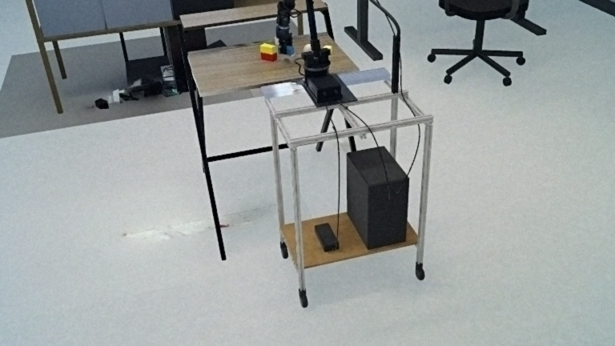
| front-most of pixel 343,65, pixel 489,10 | pixel 343,65 |
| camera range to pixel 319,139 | 2.04 m |
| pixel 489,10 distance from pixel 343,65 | 1.63 m |
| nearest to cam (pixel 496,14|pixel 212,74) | pixel 212,74 |
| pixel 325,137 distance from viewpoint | 2.04 m |
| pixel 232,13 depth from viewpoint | 2.73 m |
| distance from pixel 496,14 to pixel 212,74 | 2.04 m |
